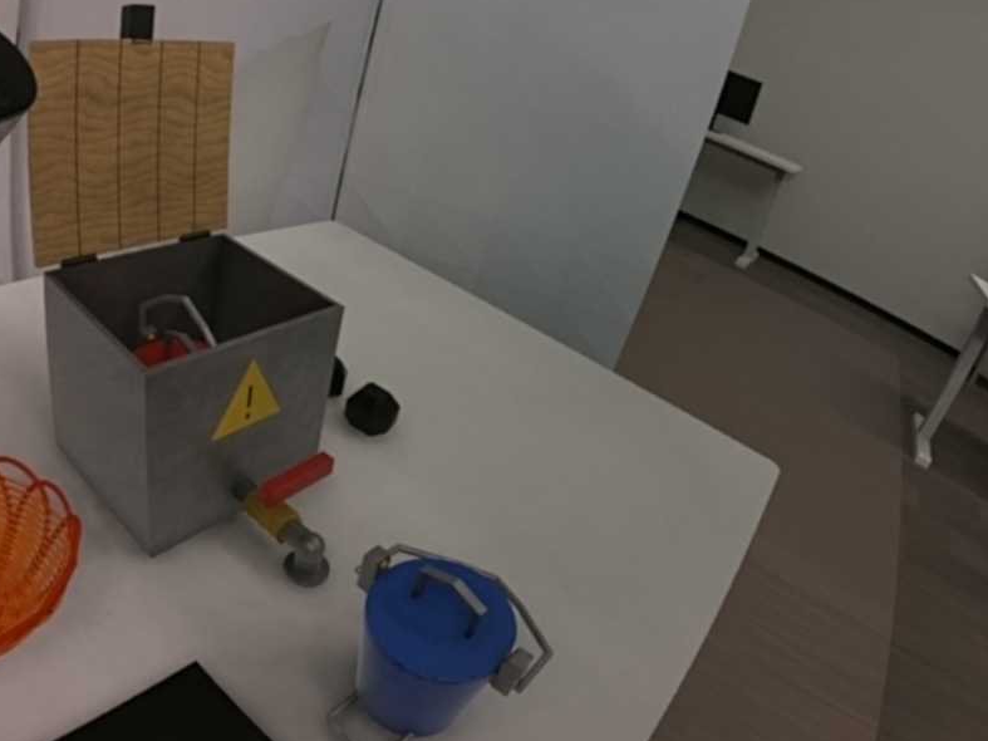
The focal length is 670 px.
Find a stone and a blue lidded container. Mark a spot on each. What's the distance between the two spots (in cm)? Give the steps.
Stone: at (374, 401), depth ≈ 45.4 cm
Blue lidded container: at (472, 626), depth ≈ 24.8 cm
Gap in the image plane ≈ 8.9 cm
Depth gap = 45.4 - 24.8 = 20.6 cm
Straight-line distance = √(gap in the image plane² + depth gap²) = √(8.9² + 20.6²) = 22.4 cm
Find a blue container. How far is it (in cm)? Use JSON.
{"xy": [391, 707], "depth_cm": 25.3}
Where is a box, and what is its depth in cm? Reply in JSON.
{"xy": [142, 176], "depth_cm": 34.9}
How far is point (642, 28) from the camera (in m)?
0.66
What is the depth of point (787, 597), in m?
1.43
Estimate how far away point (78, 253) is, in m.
0.33
